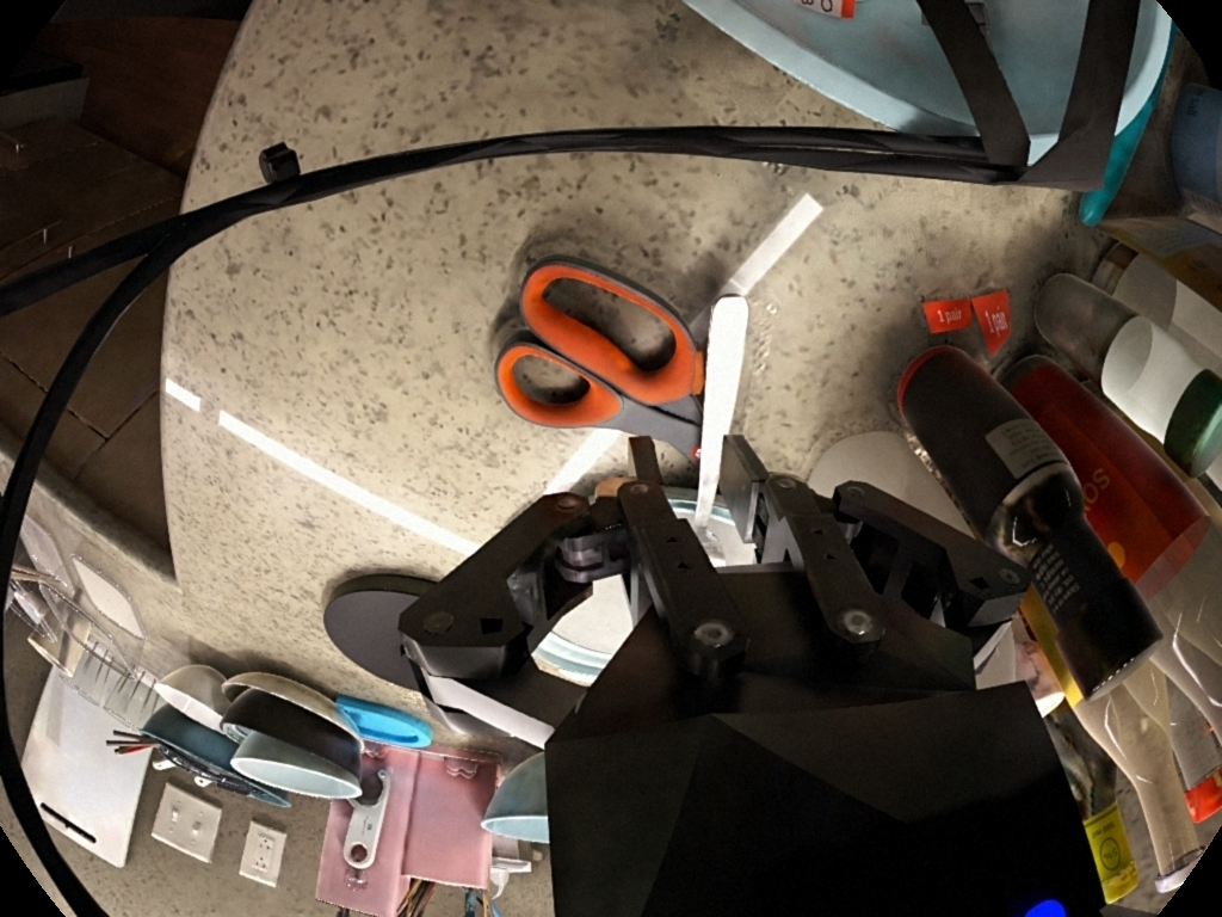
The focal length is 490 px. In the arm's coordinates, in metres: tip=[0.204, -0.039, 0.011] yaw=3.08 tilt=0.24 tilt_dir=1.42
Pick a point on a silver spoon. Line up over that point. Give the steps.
Silver spoon: at (729, 363)
Going straight down, the gripper lands at: (673, 410)
Offset right in the picture ≈ 0.018 m
Offset up in the picture ≈ 0.026 m
Picture right, in the arm's axes = (cos(yaw), sin(yaw)) = (cos(3.08), sin(3.08)) = (-0.998, 0.062)
Picture up, in the arm's axes = (-sin(yaw), cos(yaw)) = (-0.062, -0.998)
Move = offset right * picture right + offset up * picture up = 0.018 * (-0.998, 0.062) + 0.026 * (-0.062, -0.998) = (-0.020, -0.025) m
Goal = tip + move = (0.204, -0.039) + (-0.020, -0.025) = (0.184, -0.064) m
Length of the move = sqrt((-0.020)^2 + (-0.025)^2) = 0.032 m
Lined up before the move (within 0.02 m)? 0.032 >= 0.02, so no
